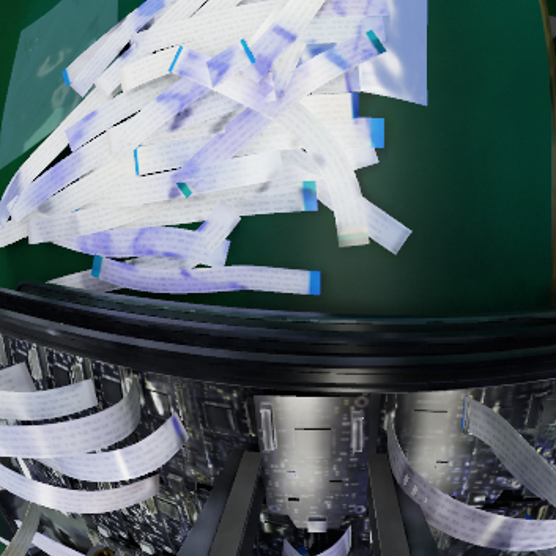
Depth estimate for the circuit board at x=303, y=446, please.
A: 6.2 cm B: 13.4 cm C: 2.9 cm
B: 13.4 cm
Can you estimate how far the circuit board at x=303, y=446 is from the spot at x=318, y=14?
A: 6.6 cm B: 12.1 cm C: 22.0 cm
C: 22.0 cm
Could you estimate how far the spot at x=252, y=163 is from the camera?
A: 43.1 cm B: 90.1 cm C: 20.6 cm D: 188.2 cm
C: 20.6 cm
For this image, determine the depth of the spot at x=318, y=14.
A: 18.0 cm B: 28.0 cm
A: 18.0 cm
At what distance from the camera does the spot at x=470, y=163 appear?
A: 9.2 cm B: 18.7 cm C: 37.9 cm D: 4.5 cm
B: 18.7 cm
